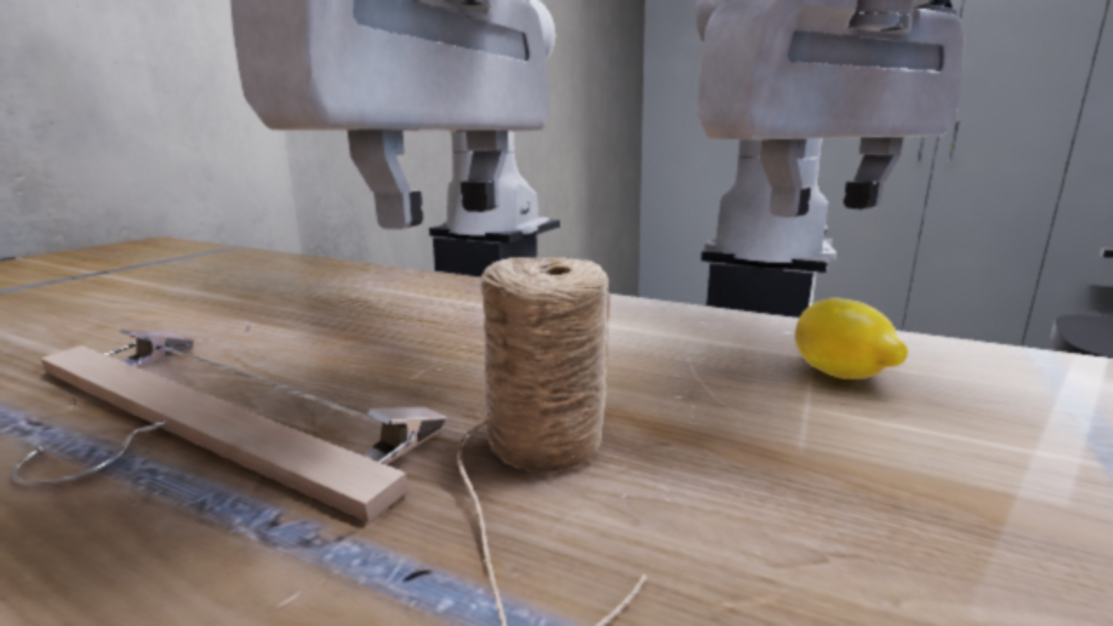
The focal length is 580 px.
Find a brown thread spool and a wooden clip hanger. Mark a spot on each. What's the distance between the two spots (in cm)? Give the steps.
Brown thread spool: at (539, 432), depth: about 31.0 cm
Wooden clip hanger: at (280, 456), depth: about 31.4 cm
Gap across the image: about 14.0 cm
Depth gap = 31.4 - 31.0 = 0.4 cm
Distance = sqrt(gap across the image^2 + depth gap^2) = sqrt(14.0^2 + 0.4^2) = 14.0 cm
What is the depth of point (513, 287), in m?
0.292
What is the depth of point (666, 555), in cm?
25.9
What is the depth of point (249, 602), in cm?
23.3
